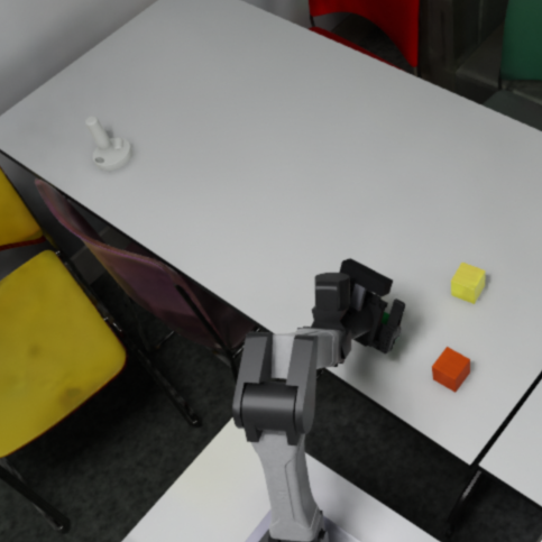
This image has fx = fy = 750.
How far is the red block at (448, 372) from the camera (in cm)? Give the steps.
Real size ≈ 6.7 cm
Edges: (442, 384), (460, 353)
Size in the image = √((460 − 442)² + (384 − 353)²) = 36 px
Distance from the camera = focal length × real size ÷ size in the image = 750 × 6.7 ÷ 36 = 139.6 cm
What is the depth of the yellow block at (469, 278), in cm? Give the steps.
Real size ≈ 6.9 cm
Edges: (461, 299), (474, 266)
Size in the image = √((474 − 461)² + (299 − 266)²) = 35 px
Distance from the camera = focal length × real size ÷ size in the image = 750 × 6.9 ÷ 35 = 147.9 cm
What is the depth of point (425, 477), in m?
2.065
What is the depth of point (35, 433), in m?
1.708
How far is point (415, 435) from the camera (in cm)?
213.3
